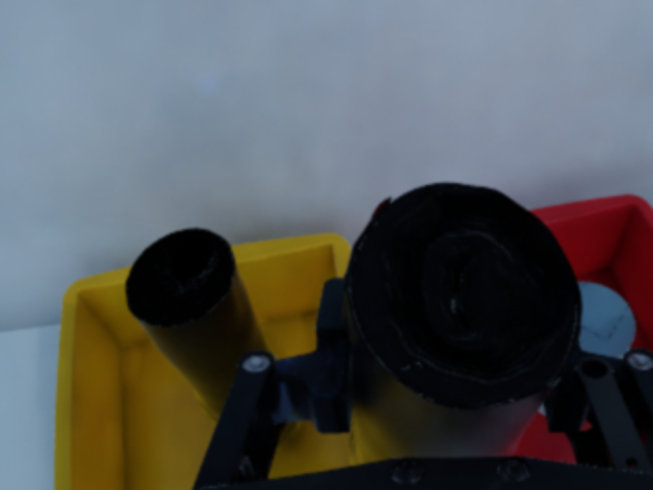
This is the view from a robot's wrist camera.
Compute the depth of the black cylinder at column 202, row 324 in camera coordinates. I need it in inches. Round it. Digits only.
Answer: 9
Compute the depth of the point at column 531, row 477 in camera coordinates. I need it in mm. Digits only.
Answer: 85
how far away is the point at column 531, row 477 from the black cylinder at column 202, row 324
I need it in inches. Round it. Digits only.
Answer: 6
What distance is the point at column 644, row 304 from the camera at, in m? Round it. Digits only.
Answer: 0.35
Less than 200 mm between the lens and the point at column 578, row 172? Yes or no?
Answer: No.
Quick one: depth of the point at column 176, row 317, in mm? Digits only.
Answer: 227
